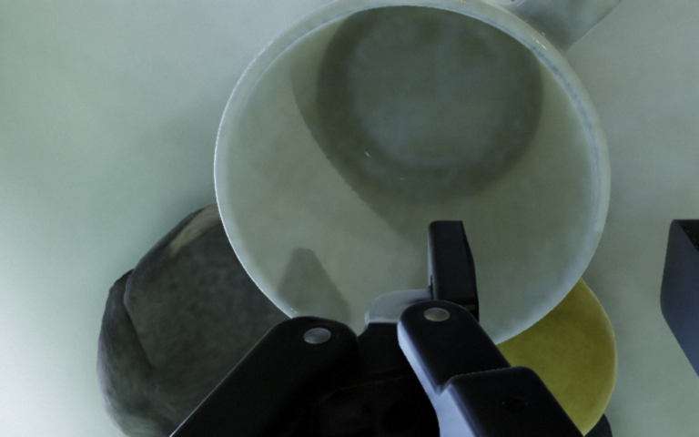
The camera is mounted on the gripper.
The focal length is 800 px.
How far in the gripper's pointing direction does the surface at <187, 59> lie beyond the fingertips? Report lengths in centimetres. -> 12.8
Tell me the sideways offset of the surface at <187, 59> relative to the end effector. Report lengths in centimetres. Positive means right. -> -11.2
Sideways distance, fingertips to the surface at <564, 205>? Report lengths in centimetres. Positive means right. -> +0.9
